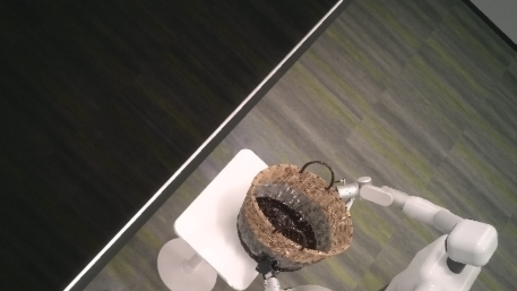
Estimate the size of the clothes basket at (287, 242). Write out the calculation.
Actual size ≈ 43.9 cm
Opposite edges: (237, 236), (339, 197)
Size in pixels = √((339 − 237)² + (236 − 197)²) = 109 px
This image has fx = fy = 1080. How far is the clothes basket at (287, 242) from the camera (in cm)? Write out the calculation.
Distance from the camera = focal length × actual size ÷ size in pixels = 1080 × 43.9 ÷ 109 = 435.0 cm
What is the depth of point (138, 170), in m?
5.081
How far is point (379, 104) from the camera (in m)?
6.007
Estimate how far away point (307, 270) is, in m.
5.268
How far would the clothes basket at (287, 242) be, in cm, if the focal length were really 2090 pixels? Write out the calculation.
Distance from the camera = focal length × actual size ÷ size in pixels = 2090 × 43.9 ÷ 109 = 841.8 cm
